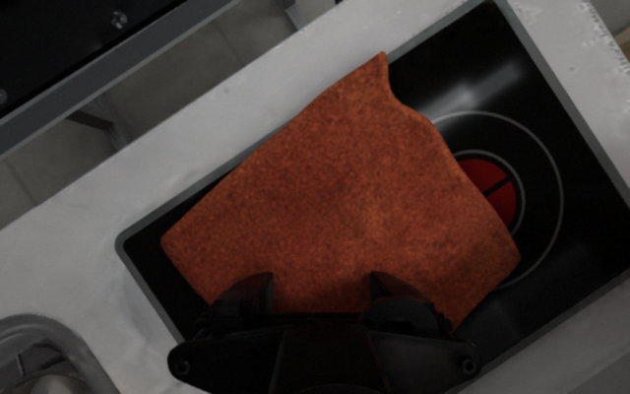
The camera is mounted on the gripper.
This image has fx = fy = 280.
Q: Tell me how far into the scene the point at (6, 68) sits, measured from the camera. I need it in cm.
A: 16.5 cm.
Q: how far away is the point at (464, 92) from the camera in this shot
I need it in cm.
A: 16.6 cm.
Q: Give the depth of the point at (454, 152) relative to the camera. I need it in cm.
A: 16.6 cm.
Q: What distance separates the point at (76, 190) from the camera, in cm?
A: 17.2 cm.
Q: What depth would a depth sensor at the camera report for the point at (8, 69), in cm?
A: 16.5 cm.
Q: I want to know how far the point at (495, 381) is from the camera. I need it in cm.
A: 17.5 cm.
